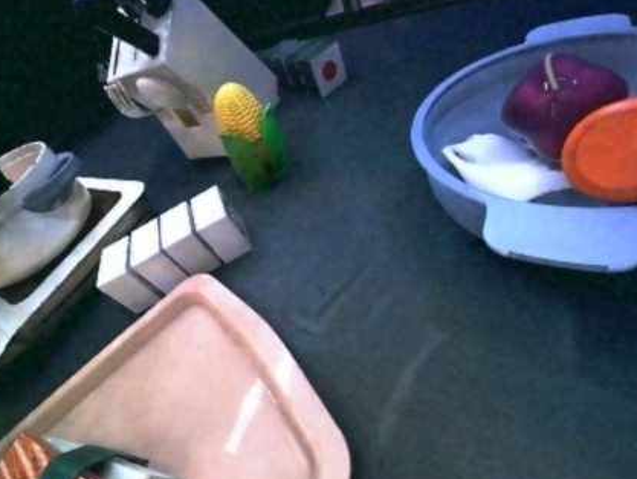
the orange round toy seen at column 604, row 143 distance from viewpoint: 11 cm
the spot at column 408, row 296 depth: 17 cm
the spot at column 576, row 87 distance to camera: 12 cm
distance between the white pot seen at column 48, row 213 and the orange round toy seen at column 604, row 143: 30 cm
proximity winner the white pot seen at column 48, row 213 vs the spot at column 480, row 233: the spot at column 480, row 233
the spot at column 559, row 461 or the spot at column 631, row 94 nearer camera: the spot at column 559, row 461
3D dist the spot at column 631, row 94 to the spot at column 147, row 237: 28 cm
viewer distance to the spot at column 147, row 237: 21 cm
